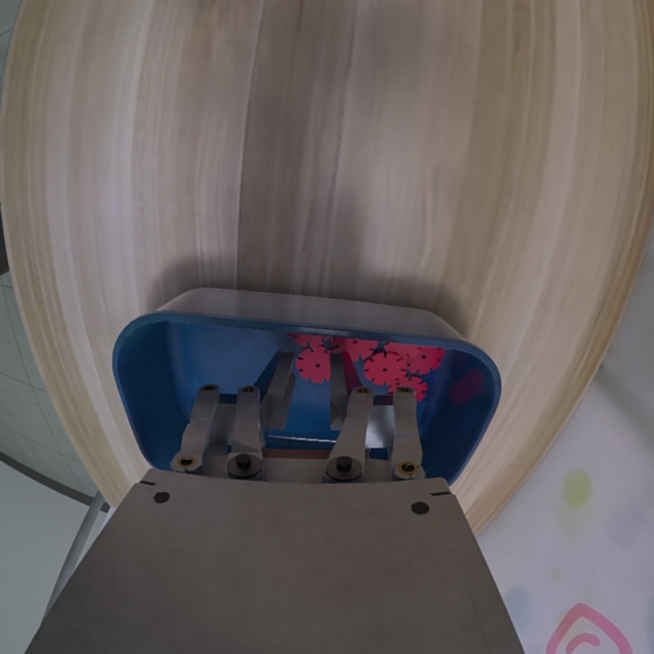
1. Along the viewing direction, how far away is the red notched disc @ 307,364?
233mm
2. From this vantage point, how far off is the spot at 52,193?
169mm
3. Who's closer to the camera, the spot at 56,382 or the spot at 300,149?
The spot at 300,149
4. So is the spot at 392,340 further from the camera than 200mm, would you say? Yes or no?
No
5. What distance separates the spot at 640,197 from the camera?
168mm
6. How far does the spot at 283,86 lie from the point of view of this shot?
151mm
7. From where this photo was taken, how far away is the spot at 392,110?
158mm
